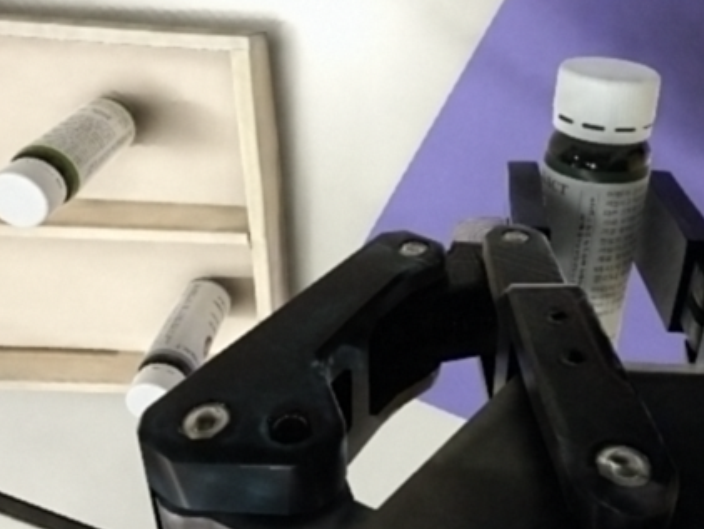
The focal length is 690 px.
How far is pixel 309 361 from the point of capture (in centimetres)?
9.4

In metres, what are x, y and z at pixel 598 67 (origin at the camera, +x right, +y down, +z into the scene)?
(0.053, -0.042, 0.138)

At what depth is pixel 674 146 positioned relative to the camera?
29.2cm

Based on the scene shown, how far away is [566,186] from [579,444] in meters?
0.083

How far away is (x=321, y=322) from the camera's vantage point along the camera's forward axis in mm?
101

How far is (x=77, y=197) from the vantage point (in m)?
0.344

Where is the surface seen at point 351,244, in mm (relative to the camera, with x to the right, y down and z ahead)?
(3, -11, 342)

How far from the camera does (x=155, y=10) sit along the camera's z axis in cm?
29.4

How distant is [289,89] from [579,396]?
0.249 meters

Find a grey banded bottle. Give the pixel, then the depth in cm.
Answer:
[181, 342], 31.4 cm

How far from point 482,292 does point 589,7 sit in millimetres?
199

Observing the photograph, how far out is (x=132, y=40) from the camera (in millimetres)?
274

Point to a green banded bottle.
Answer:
[92,137]

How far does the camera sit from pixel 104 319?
1.250 ft

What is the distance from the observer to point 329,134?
313 mm
